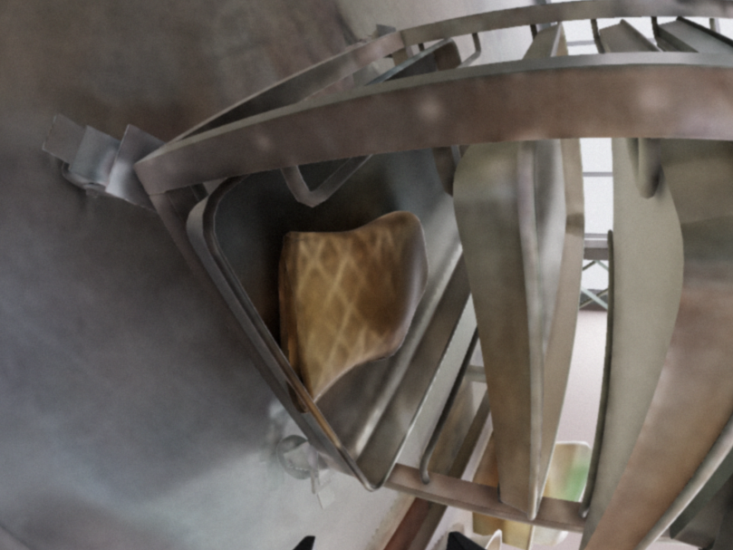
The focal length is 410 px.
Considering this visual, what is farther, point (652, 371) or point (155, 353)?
point (155, 353)

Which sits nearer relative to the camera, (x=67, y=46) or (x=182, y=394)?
(x=67, y=46)

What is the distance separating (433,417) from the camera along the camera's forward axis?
1.15 metres

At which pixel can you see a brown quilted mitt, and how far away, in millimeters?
(384, 271), 435 millimeters

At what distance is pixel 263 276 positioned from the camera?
0.34m

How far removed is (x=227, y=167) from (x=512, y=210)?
167mm

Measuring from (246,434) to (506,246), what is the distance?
0.49m

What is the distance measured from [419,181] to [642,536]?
0.52m

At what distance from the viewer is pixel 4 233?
268 mm

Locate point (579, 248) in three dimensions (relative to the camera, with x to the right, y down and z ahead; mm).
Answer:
(386, -48, 682)

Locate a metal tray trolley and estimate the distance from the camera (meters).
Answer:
(677,94), 0.109 meters

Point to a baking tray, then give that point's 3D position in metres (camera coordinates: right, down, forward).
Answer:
[531,314], at (0.079, 0.019, 0.188)

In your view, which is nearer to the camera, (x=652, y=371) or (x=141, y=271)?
(x=652, y=371)

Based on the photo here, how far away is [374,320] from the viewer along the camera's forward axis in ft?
1.38

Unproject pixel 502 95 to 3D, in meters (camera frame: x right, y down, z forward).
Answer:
(0.053, -0.069, 0.144)

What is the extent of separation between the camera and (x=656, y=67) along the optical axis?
0.353ft

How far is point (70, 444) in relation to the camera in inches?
12.65

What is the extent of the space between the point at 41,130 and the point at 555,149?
2.230ft

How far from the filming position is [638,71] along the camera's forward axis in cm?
11.2

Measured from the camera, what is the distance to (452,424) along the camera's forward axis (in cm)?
130.6
